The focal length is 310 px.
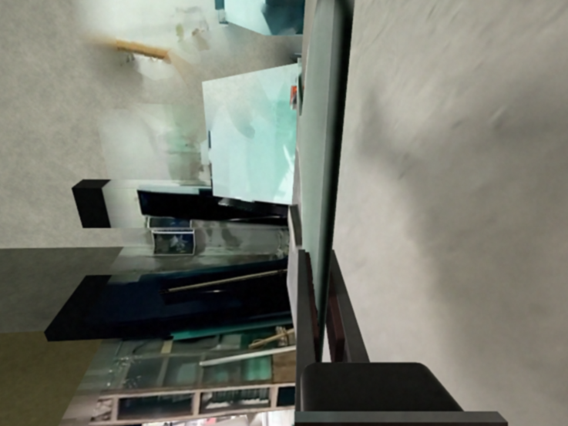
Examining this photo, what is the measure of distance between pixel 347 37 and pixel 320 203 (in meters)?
0.051

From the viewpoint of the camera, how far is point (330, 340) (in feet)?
0.400

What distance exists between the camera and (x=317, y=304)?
0.127 m

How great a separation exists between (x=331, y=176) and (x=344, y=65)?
3.2 centimetres

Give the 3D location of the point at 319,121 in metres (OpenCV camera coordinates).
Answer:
(0.013, -0.033, 0.111)

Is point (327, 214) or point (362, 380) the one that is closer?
point (362, 380)

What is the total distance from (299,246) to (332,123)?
2.553 ft

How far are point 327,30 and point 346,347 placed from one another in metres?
0.099

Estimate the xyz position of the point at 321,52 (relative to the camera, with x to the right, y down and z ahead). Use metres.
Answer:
(0.013, -0.054, 0.104)

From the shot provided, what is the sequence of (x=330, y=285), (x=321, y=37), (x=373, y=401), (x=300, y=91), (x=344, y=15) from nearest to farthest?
(x=373, y=401), (x=344, y=15), (x=321, y=37), (x=330, y=285), (x=300, y=91)

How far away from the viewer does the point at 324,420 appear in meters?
0.039

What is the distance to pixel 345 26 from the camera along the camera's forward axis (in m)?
0.079

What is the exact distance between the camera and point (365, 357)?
9.8 cm

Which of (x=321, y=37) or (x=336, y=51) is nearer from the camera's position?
(x=336, y=51)

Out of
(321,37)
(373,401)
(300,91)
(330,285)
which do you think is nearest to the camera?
(373,401)

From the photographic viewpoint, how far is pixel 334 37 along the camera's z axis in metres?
0.080

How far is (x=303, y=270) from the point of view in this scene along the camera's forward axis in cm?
14.0

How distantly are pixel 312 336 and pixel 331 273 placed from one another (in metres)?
0.038

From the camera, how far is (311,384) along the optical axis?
0.164ft

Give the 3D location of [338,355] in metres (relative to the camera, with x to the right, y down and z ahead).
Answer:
(0.020, 0.051, 0.110)

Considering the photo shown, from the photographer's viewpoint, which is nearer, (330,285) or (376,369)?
(376,369)

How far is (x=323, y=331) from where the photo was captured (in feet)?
0.445

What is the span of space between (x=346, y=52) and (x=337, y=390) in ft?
0.256
